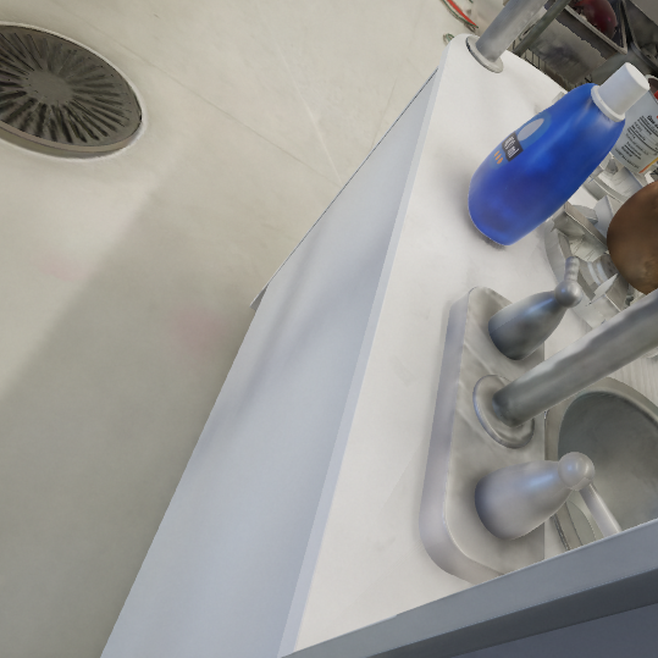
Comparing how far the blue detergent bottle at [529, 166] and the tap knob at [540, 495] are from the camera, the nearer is the tap knob.
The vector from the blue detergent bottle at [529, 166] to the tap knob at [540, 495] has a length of 20 cm.
